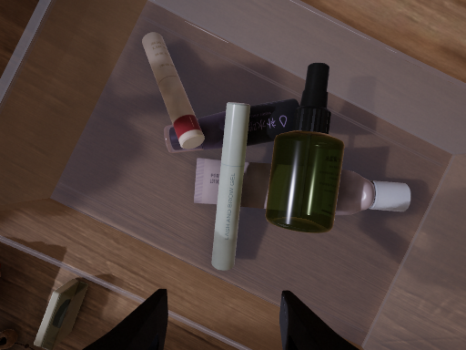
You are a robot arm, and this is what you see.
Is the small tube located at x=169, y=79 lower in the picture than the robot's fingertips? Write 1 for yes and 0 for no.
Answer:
0
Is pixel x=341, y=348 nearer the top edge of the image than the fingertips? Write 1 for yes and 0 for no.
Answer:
0
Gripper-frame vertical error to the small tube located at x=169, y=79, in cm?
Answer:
up: 7.7 centimeters
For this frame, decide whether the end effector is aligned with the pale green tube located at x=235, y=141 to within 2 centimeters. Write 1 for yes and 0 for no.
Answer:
0
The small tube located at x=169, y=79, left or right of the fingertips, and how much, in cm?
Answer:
left: 3.6 centimeters
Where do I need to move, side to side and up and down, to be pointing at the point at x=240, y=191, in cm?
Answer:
right: 0.9 centimeters, then up: 0.8 centimeters
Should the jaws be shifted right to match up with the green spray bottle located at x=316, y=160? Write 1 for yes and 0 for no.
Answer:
1
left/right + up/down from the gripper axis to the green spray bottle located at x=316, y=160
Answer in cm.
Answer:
right: 5.0 centimeters, then up: 3.5 centimeters
